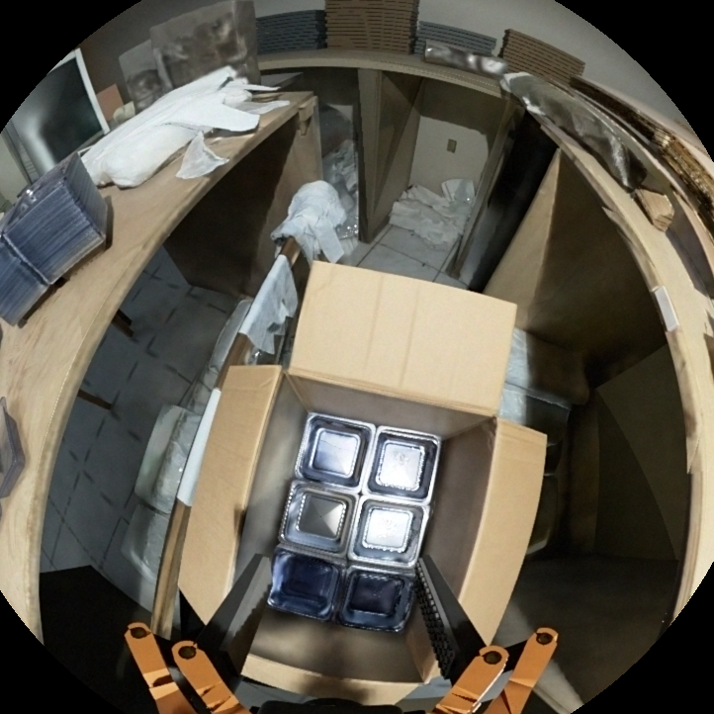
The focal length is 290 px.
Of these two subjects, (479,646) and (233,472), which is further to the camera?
(233,472)

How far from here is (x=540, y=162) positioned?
80.0 cm

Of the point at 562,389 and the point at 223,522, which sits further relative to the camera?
the point at 562,389

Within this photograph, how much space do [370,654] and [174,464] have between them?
1.175m

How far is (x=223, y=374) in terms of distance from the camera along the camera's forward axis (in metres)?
0.512

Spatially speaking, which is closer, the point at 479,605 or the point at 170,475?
the point at 479,605

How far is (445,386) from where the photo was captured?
0.284 metres

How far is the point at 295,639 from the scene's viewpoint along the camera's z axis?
0.231 m

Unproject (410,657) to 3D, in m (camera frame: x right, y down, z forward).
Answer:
(0.074, 0.384, 0.218)

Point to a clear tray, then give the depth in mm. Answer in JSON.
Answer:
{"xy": [409, 475], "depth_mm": 413}

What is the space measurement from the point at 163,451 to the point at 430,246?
192.6 cm

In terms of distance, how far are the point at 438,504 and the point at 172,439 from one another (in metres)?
1.207

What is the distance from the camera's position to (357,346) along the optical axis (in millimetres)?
292

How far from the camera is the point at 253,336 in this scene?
567 mm

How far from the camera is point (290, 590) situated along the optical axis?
32.2 centimetres

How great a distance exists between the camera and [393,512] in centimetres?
39.4

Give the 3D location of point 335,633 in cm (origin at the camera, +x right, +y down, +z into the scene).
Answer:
(-2.6, 38.4, 26.6)

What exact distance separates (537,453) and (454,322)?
0.656ft
